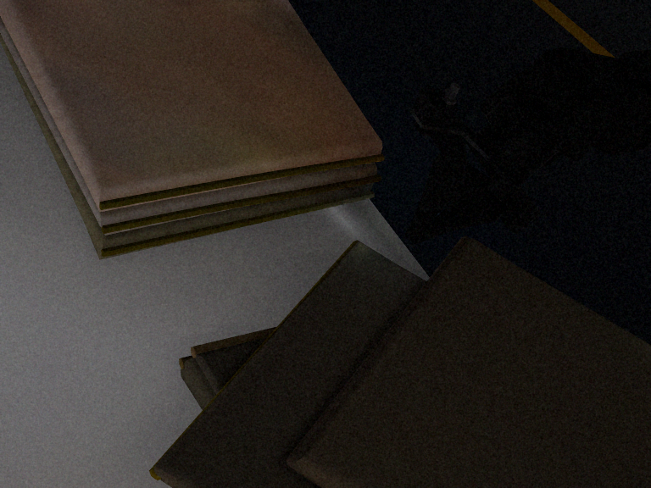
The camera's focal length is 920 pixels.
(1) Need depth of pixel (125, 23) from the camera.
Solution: 113.4 cm.
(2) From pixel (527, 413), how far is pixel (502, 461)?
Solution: 6.2 cm.
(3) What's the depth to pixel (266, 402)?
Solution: 78.1 cm.
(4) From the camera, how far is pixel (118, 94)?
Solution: 103.2 cm.
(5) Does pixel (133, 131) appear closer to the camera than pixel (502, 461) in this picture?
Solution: No.
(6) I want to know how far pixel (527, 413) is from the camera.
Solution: 81.0 cm.
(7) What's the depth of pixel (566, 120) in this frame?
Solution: 72.8 cm.
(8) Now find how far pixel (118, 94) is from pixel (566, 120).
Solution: 52.4 cm.
